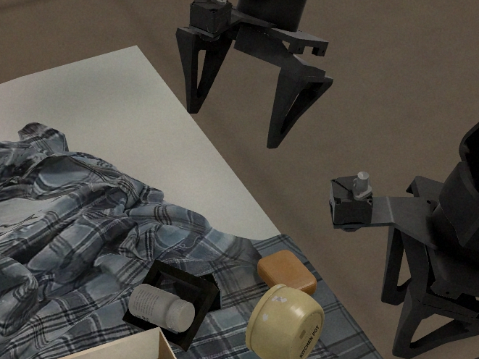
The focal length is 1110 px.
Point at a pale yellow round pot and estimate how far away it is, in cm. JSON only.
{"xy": [280, 344], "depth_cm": 103.3}
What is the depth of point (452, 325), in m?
0.771
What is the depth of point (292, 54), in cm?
92.7
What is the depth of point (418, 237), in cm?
72.6
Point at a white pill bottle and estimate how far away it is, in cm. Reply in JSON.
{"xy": [156, 308], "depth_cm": 106.4}
